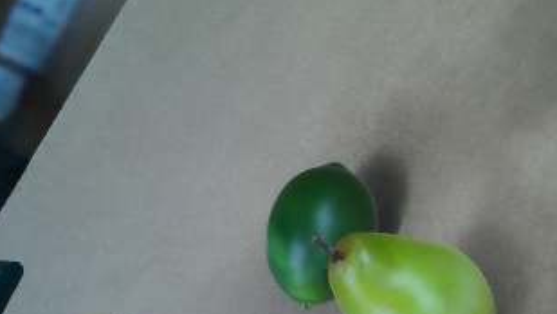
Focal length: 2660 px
Can you see whether the green pear @ column 404, row 289 or point column 94, row 127 is farther from the camera? Answer: point column 94, row 127
Looking at this photo, what's the depth of point column 47, row 145? Answer: 1.79m
The green pear @ column 404, row 289 is how far from point column 94, row 127? Answer: 0.49m
How far is point column 219, row 269 from me, looking through this camera? Answer: 1.56m
